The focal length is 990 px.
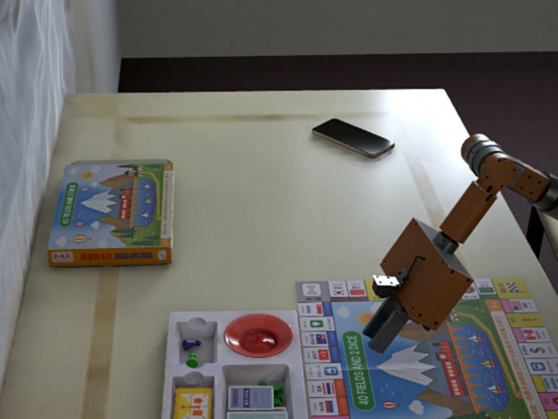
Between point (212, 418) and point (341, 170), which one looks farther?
point (341, 170)

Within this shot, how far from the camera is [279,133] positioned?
2057mm

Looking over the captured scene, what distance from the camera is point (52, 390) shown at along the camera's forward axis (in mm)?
1380

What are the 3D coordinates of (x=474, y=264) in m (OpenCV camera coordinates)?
(0.331, 0.092, 1.667)

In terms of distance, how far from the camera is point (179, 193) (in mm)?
1844

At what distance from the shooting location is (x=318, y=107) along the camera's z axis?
2167 mm

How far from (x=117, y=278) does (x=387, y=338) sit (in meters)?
0.483

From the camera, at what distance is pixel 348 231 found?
68.66 inches

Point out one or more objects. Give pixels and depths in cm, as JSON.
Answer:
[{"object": "colourful game box", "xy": [101, 230], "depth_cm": 166.0}, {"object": "black phone", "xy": [342, 132], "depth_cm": 204.6}, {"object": "red round plastic dish", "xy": [249, 328], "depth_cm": 147.4}]

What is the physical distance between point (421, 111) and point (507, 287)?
655 millimetres

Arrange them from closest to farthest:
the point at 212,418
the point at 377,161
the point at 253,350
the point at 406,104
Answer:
the point at 212,418 → the point at 253,350 → the point at 377,161 → the point at 406,104

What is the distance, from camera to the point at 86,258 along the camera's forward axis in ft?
5.328

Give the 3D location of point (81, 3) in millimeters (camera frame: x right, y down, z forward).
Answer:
(-542, -564, 2707)

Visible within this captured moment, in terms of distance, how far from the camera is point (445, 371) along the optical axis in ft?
4.691

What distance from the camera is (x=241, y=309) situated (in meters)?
1.547

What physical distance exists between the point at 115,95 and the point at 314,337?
936 mm

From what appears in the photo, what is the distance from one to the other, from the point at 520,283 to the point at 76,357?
2.366 ft

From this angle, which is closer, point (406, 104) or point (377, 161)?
point (377, 161)
